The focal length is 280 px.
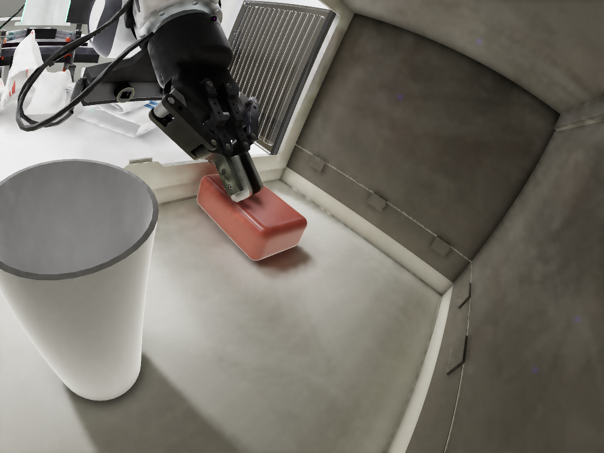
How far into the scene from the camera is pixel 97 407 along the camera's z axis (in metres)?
0.094

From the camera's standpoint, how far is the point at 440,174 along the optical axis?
0.288m

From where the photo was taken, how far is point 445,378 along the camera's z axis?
0.148 meters

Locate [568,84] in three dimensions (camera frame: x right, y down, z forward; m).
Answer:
(0.207, -0.111, 0.129)

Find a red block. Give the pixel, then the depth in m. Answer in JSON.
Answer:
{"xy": [240, 221], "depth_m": 0.232}

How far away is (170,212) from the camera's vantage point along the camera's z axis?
24.9 centimetres

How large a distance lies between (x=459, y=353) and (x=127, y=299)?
0.185 meters

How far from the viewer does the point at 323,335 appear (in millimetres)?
202

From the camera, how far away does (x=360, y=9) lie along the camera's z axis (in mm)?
261

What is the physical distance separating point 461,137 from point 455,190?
0.196 ft

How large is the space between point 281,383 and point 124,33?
14.74 inches

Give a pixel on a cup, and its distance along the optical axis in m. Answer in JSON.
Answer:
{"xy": [75, 321], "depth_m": 0.059}

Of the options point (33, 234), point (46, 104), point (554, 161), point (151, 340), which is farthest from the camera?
point (46, 104)

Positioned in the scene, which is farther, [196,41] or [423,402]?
[196,41]

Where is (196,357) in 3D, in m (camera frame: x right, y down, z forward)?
(-0.063, 0.078, 0.148)

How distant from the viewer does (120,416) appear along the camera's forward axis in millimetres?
98

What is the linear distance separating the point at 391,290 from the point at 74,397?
287 mm

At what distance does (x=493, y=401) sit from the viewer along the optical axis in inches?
3.36
